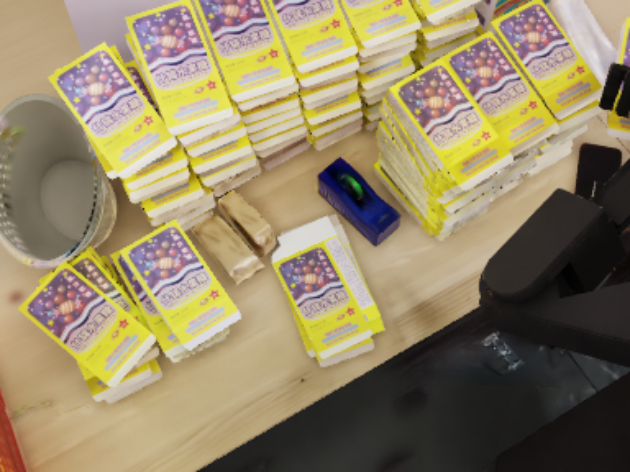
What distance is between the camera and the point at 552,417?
7.077 feet

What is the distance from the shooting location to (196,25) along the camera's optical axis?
4.298ft

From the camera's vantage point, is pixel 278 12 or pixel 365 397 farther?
pixel 365 397

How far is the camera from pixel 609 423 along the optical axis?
6.265 feet

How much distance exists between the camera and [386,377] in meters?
2.200

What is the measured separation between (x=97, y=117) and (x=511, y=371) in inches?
51.83

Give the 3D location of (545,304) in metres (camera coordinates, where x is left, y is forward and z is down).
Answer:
(-0.272, 1.049, 0.080)

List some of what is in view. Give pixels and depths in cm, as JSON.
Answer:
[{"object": "yellow carton", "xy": [207, 300], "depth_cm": 134.7}, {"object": "candy carton", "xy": [95, 344], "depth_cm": 131.3}, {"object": "grey plastic waste basket", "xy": [33, 172], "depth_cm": 159.2}, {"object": "candy box", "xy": [317, 266], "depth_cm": 153.0}, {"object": "blue tape dispenser", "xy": [374, 223], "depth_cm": 152.6}]

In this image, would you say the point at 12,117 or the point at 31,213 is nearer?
the point at 12,117

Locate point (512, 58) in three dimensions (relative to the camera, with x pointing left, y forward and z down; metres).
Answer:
(-0.312, 1.401, -0.281)

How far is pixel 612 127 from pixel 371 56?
1.246ft

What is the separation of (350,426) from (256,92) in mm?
1090

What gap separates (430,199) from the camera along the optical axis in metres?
1.421

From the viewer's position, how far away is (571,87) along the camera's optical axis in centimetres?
138.8

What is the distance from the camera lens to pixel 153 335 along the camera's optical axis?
1318 mm

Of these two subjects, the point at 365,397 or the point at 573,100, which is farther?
the point at 365,397

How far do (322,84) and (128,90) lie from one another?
0.302m

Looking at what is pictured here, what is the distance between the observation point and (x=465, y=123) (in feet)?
4.327
